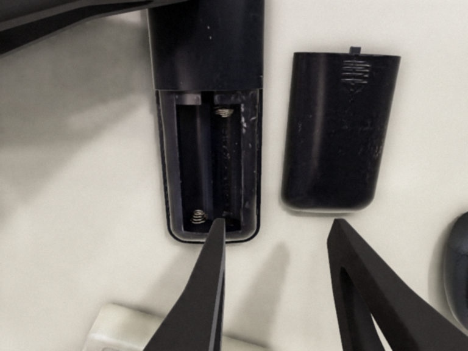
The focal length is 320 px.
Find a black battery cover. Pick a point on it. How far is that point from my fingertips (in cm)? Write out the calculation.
Where the fingertips would meet: pixel (277, 228), depth ≈ 10.9 cm
Black battery cover: pixel (330, 158), depth ≈ 11.3 cm
Ahead = object depth - fingertip depth = 11.3 - 10.9 = 0.4 cm
Right of the fingertips ≈ 2.0 cm
Down from the fingertips ≈ -2.4 cm
Straight-line distance = √(ahead² + right² + down²) = √(0.4² + 2.0² + (-2.4)²) = 3.1 cm
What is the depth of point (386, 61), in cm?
10.5
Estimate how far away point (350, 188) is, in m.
0.117
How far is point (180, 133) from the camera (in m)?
0.115
